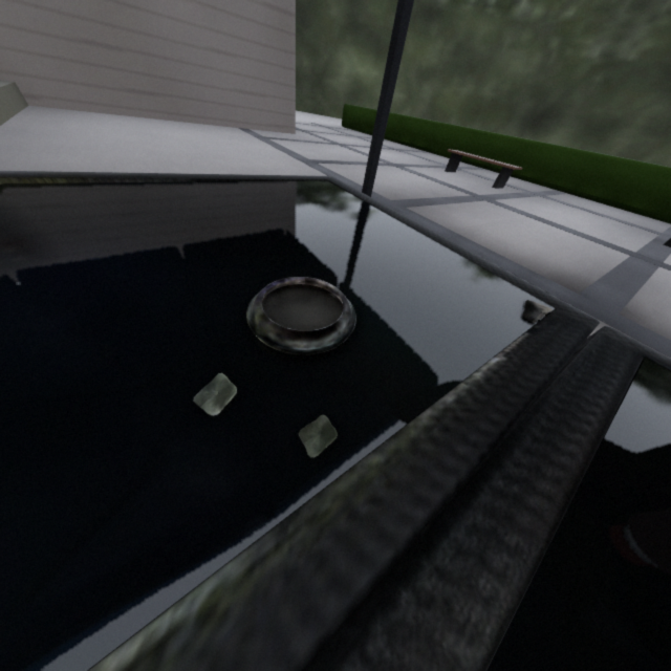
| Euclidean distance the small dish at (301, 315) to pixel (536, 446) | 0.24 m |
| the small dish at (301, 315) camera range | 0.25 m |
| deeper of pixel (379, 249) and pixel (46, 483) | pixel (379, 249) |
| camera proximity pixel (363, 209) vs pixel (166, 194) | pixel (166, 194) |
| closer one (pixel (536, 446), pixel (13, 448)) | pixel (13, 448) |
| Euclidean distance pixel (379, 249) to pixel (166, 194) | 0.45 m |
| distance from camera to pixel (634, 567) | 0.14 m |
